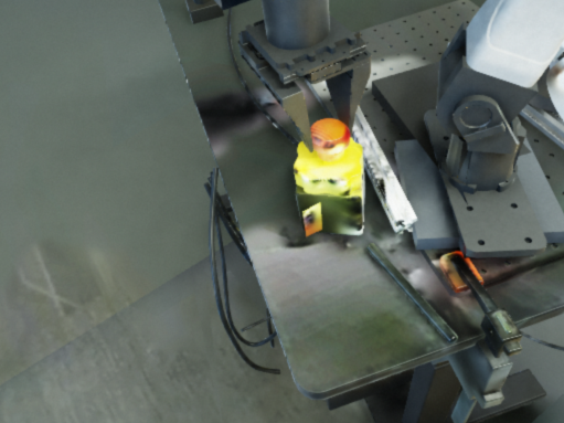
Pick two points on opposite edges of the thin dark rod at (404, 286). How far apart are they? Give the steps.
Actual size ≈ 12.2 cm
Opposite edges: (368, 245), (455, 342)
Size in the image = √((455 - 368)² + (342 - 245)²) = 130 px
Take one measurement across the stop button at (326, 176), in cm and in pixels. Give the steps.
Actual size ≈ 6.8 cm
Opposite edges: (294, 177), (364, 176)
Size in the image = √((364 - 294)² + (177 - 176)²) = 70 px
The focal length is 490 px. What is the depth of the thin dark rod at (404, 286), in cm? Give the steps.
Distance = focal length · actual size / size in the image = 490 · 12.2 / 130 = 46.0 cm
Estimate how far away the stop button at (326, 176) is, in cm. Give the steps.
Distance = focal length · actual size / size in the image = 490 · 6.8 / 70 = 47.6 cm
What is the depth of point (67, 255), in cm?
185.5
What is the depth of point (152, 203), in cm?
196.3
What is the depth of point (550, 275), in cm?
46.7
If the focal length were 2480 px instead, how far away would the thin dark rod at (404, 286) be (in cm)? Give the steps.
Distance = focal length · actual size / size in the image = 2480 · 12.2 / 130 = 232.7 cm
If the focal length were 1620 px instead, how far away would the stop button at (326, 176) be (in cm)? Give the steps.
Distance = focal length · actual size / size in the image = 1620 · 6.8 / 70 = 157.4 cm
